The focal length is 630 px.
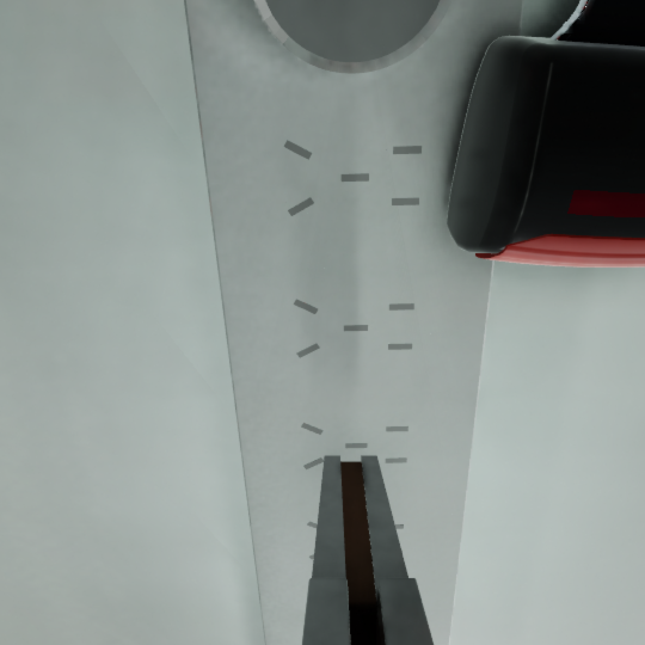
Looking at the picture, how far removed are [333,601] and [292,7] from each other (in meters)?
0.113

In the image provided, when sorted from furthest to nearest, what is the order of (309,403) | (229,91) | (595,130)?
1. (309,403)
2. (229,91)
3. (595,130)

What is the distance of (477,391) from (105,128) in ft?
0.391

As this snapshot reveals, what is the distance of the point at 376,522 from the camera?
0.414ft

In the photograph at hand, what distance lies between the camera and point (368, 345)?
0.566 feet

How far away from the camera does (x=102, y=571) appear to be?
9.04 inches

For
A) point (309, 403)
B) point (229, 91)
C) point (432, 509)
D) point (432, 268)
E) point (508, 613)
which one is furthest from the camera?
point (508, 613)

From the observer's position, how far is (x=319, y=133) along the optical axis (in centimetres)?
14.1

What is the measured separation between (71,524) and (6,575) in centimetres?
3.8

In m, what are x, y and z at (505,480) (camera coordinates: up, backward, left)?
(-0.050, -0.204, -0.058)

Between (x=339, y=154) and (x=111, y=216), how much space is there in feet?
0.193

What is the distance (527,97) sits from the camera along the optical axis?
0.366 ft

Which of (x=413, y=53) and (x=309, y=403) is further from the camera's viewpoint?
(x=309, y=403)

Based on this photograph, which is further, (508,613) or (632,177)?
(508,613)

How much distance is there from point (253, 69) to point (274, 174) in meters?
0.024

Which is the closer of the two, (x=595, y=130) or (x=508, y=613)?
(x=595, y=130)

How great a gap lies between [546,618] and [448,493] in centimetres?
8.1

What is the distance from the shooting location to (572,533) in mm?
217

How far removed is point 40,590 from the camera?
23.6 centimetres

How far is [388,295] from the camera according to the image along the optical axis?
164mm

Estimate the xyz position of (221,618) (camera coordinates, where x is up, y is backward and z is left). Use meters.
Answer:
(-0.110, -0.244, 0.038)

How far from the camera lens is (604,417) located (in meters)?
0.189

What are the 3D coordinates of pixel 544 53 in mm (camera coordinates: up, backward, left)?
(48, -110, -39)
